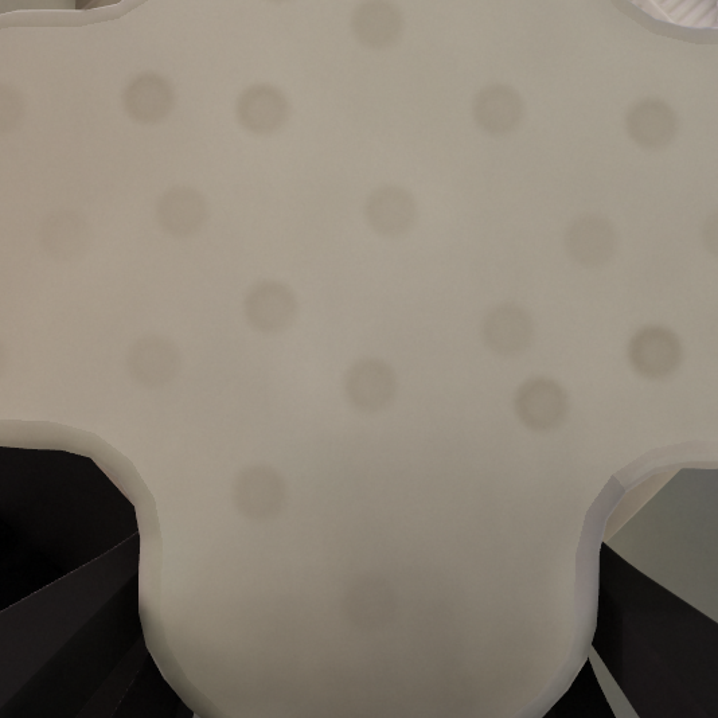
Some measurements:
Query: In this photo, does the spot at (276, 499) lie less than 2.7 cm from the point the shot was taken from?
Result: no
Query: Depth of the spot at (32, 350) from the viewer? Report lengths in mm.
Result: ~66 mm
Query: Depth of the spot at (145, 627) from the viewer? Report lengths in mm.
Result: ~66 mm
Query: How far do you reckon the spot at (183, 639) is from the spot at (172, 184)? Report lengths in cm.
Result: ~5.6 cm
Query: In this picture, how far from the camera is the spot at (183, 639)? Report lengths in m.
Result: ~0.064 m
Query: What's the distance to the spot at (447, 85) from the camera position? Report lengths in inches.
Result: ~2.5 in
